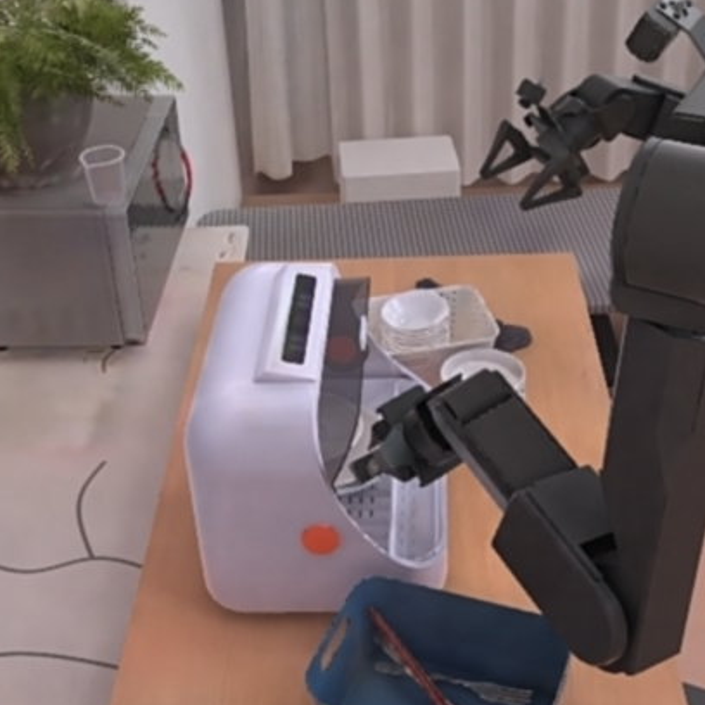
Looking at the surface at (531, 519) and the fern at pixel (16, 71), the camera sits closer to the surface at (531, 519).
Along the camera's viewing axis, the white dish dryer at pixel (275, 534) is 133 centimetres out.
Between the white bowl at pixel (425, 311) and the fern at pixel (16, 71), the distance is 69 centimetres.
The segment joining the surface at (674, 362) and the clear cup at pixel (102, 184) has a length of 113 centimetres.
